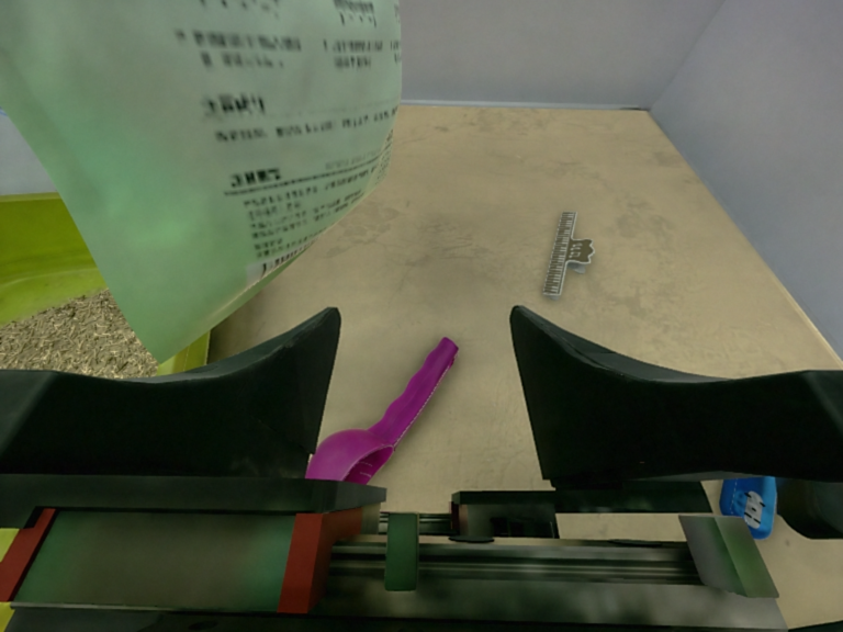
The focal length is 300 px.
fingertip plane to the clip located at <568, 258>: 17.0cm.
the clip located at <568, 258> left-right relation to gripper: Right.
the spot at <589, 224> lateral displacement from the jaws: Right: 22.9cm.
the spot at <589, 224> forward distance from tips along the tool axis: 24.4cm.
the spot at <505, 336> horizontal side vs hand: Right.
side offset from the gripper to the spot at <540, 222>: Right: 16.0cm.
the spot at <540, 222> depth: 40.9cm.
